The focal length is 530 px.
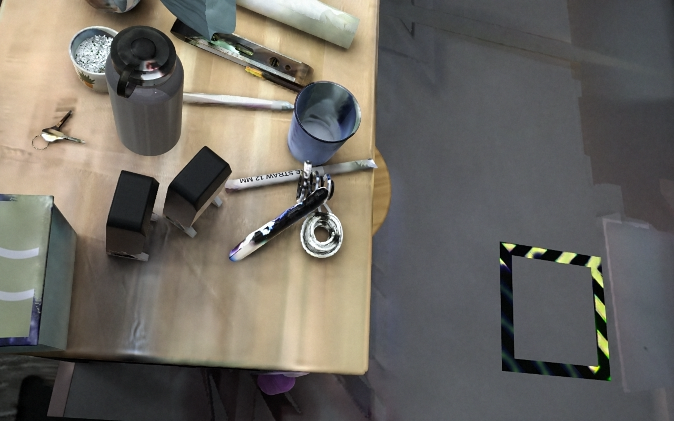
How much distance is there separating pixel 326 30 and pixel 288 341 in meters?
0.51

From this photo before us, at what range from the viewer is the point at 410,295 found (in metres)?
1.89

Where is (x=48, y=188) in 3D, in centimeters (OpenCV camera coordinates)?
(-40.0, -3.0, 73.3)

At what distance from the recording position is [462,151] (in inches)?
83.67

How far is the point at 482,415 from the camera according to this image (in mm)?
1840

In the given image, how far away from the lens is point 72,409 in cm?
150.7

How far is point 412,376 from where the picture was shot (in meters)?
1.81

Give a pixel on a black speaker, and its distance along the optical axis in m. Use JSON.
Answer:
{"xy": [191, 202], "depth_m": 0.620}

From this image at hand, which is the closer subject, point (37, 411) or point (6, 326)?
point (6, 326)

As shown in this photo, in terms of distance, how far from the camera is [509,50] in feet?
7.70

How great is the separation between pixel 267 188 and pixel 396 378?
46.72 inches

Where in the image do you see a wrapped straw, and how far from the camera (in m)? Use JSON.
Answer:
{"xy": [255, 182], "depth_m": 0.803}

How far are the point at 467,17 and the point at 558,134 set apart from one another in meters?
0.65

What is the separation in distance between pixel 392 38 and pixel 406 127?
0.40 metres

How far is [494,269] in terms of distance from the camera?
201.6cm

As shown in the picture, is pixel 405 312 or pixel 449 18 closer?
pixel 405 312

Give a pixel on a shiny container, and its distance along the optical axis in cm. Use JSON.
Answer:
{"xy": [321, 108], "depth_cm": 83.2}

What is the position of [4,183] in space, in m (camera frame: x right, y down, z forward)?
(-0.453, -0.037, 0.719)

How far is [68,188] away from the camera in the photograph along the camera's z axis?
740 millimetres

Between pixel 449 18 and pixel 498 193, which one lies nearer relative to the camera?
pixel 498 193
